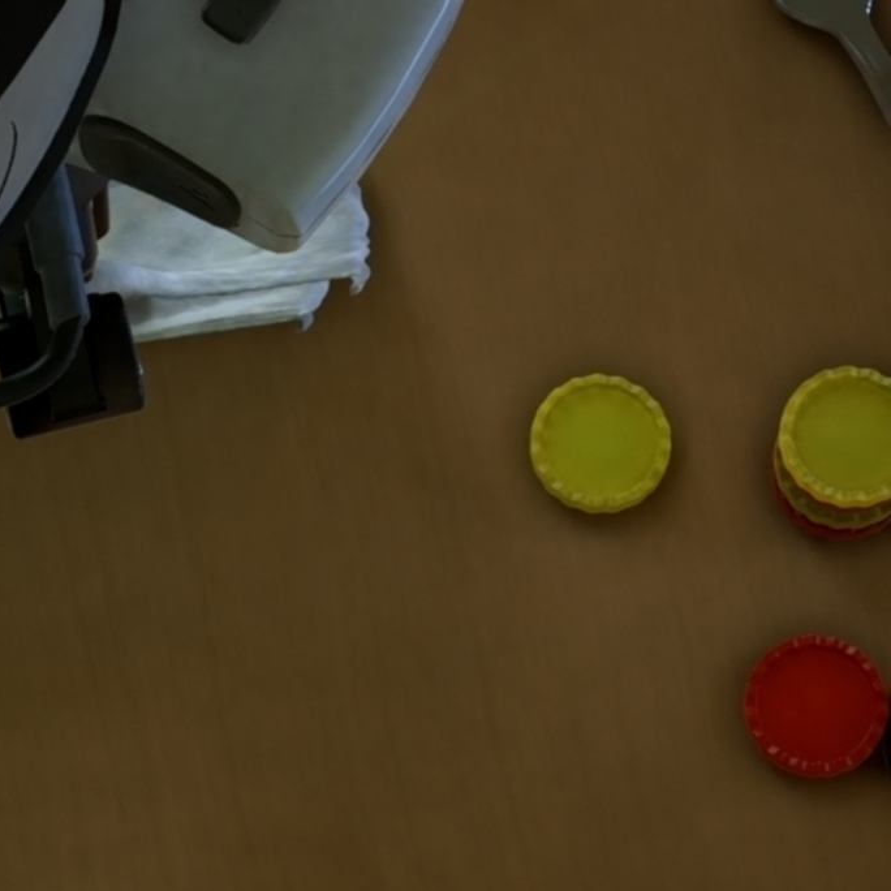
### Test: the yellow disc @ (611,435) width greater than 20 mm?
yes

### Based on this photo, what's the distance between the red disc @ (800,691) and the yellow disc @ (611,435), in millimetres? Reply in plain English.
The red disc @ (800,691) and the yellow disc @ (611,435) sit about 74 mm from each other.

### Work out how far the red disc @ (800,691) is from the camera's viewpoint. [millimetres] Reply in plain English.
The estimated depth of the red disc @ (800,691) from the camera is 1051 mm.

